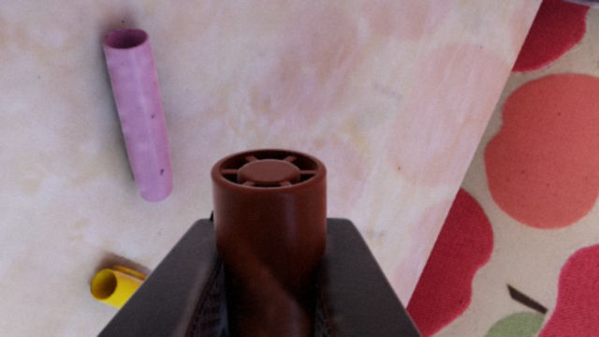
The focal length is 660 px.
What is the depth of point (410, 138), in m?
0.471
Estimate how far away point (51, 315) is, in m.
0.209
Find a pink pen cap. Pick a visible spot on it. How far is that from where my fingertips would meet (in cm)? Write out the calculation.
Where the fingertips would meet: pixel (271, 252), depth ≈ 8.4 cm
Pink pen cap: pixel (137, 99), depth ≈ 19.1 cm
Forward = object depth - fingertip depth = 19.1 - 8.4 = 10.7 cm
Right of the fingertips ≈ -4.4 cm
Down from the fingertips ≈ -3.1 cm
Total distance = sqrt(forward^2 + right^2 + down^2) = sqrt(10.7^2 + (-4.4)^2 + (-3.1)^2) = 12.0 cm
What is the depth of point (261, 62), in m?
0.265
